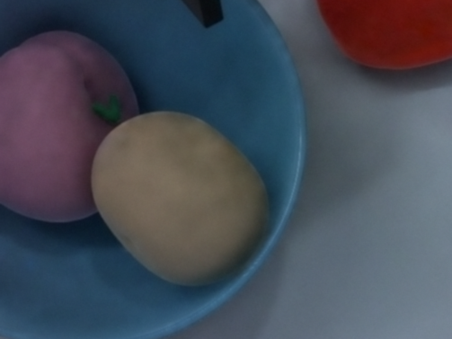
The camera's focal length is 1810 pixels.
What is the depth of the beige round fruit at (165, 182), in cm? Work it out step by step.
True span ≈ 6.5 cm
Opposite edges: (113, 130), (246, 263)
Apparent span = √((246 - 113)² + (263 - 130)²) = 188 px
Depth = focal length × true span / apparent span = 1810 × 6.5 / 188 = 62.6 cm
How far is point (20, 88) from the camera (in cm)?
63.7
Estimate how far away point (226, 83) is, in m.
0.682
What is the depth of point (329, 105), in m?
0.705
